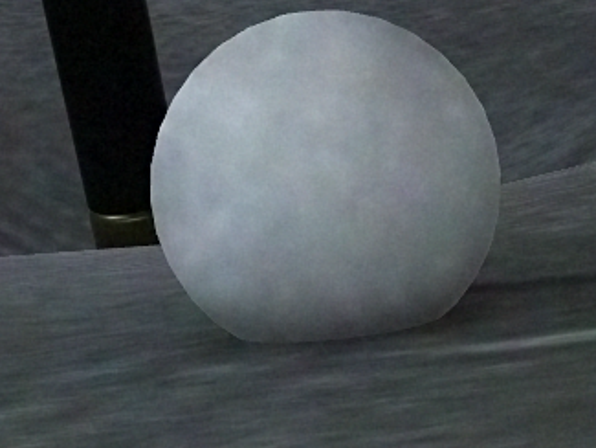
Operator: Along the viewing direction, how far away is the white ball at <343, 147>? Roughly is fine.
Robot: I'd say 43 centimetres.
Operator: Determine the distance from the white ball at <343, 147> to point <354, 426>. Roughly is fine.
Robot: Around 6 centimetres, point to point.
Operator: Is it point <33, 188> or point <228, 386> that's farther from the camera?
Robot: That would be point <33, 188>.
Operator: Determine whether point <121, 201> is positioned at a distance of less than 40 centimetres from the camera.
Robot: No.
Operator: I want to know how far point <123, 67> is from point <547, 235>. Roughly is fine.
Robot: About 21 centimetres.
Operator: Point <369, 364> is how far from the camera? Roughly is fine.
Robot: Depth: 41 centimetres.
